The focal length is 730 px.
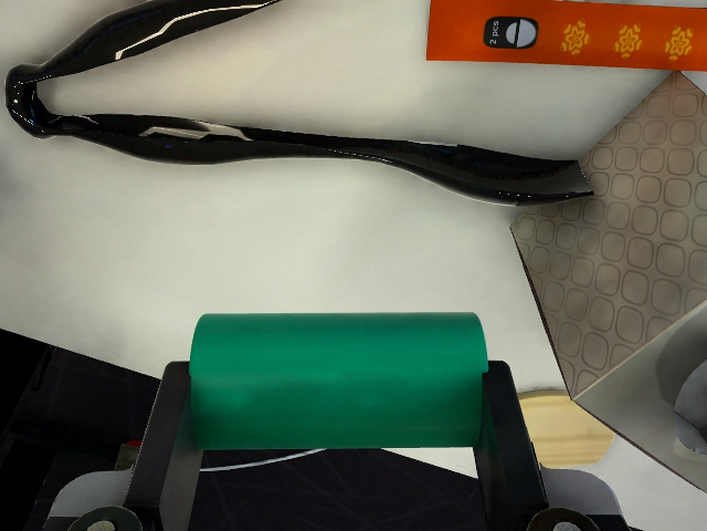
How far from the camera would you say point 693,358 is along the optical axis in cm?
26.1

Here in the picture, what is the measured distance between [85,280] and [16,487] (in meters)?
1.10

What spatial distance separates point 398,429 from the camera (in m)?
0.15

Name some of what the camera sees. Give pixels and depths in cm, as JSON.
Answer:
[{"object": "green toy block", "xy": [333, 366], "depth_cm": 14.5}]

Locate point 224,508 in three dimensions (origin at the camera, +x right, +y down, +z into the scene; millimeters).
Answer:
(-290, 547, 1638)

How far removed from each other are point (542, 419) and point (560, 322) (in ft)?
0.54

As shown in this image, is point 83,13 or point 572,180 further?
point 572,180

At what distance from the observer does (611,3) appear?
317mm

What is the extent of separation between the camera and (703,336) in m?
0.26

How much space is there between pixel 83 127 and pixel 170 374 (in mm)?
234

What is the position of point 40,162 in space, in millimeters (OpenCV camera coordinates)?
(-154, -51, 357)

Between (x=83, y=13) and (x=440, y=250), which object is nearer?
(x=83, y=13)

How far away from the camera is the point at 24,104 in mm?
336

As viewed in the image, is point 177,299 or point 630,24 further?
point 177,299

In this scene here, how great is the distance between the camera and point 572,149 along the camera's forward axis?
357 millimetres

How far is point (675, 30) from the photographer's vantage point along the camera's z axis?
0.32m

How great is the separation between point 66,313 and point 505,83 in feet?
0.87

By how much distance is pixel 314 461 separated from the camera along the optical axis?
156.0 centimetres
